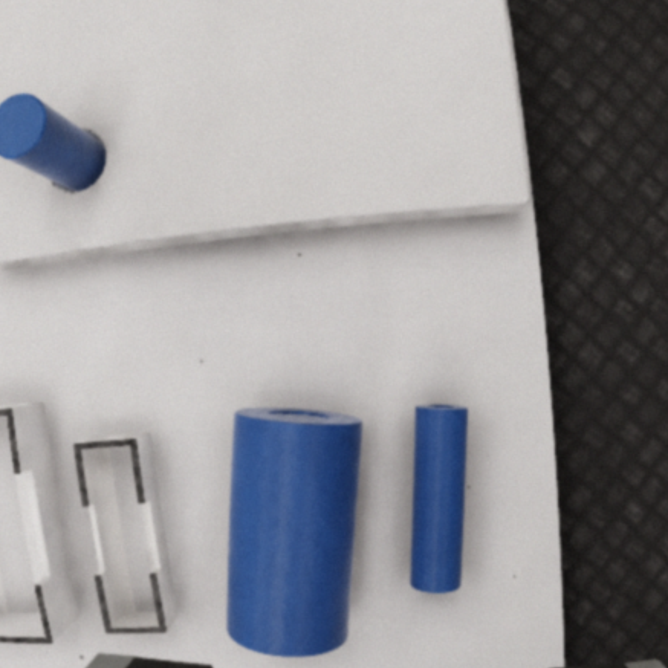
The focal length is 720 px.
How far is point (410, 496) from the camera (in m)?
0.20
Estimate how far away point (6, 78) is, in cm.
17.0
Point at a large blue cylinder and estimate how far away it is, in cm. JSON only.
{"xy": [298, 474], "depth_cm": 16.2}
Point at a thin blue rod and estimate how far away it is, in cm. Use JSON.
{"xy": [433, 497], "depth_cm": 18.2}
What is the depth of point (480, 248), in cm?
19.2
